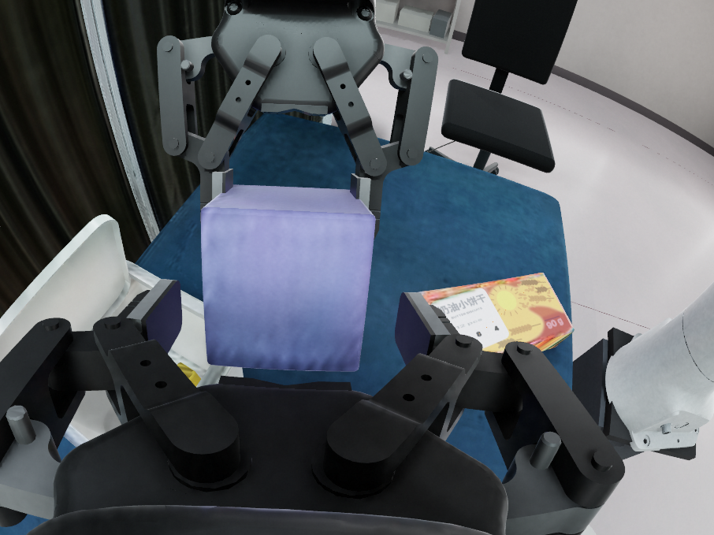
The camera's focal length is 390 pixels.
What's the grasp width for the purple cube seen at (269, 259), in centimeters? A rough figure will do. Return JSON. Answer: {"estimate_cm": 7}
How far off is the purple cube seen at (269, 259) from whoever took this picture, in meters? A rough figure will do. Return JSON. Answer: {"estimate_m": 0.15}
